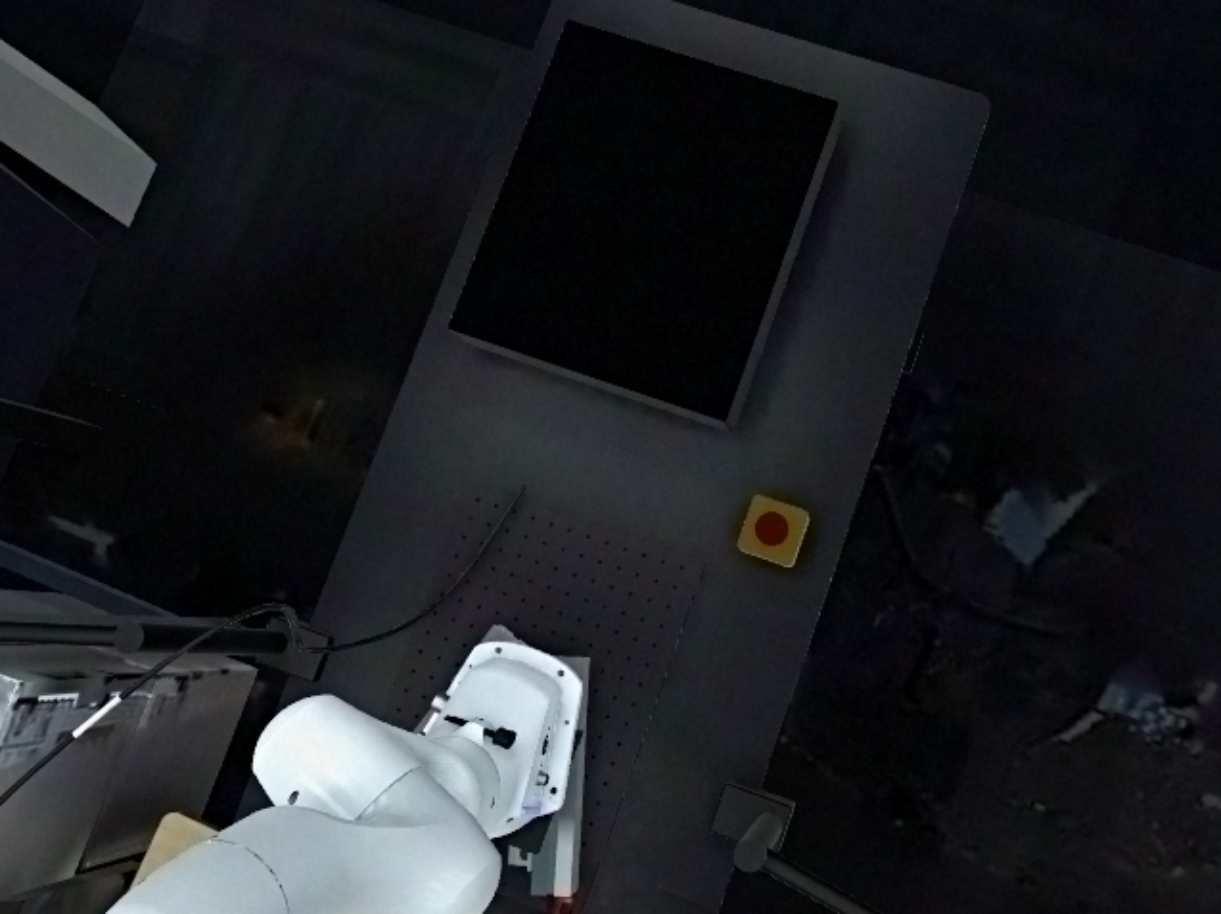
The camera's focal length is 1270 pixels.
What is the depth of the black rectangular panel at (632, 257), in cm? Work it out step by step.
True size ≈ 42.8 cm
Endpoints: (588, 384), (703, 60)
Apparent size = √((703 − 588)² + (384 − 60)²) = 344 px
Distance from the camera = focal length × true size / apparent size = 1270 × 42.8 / 344 = 158.0 cm
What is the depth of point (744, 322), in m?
1.512
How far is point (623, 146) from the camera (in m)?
1.555
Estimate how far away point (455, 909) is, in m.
1.082
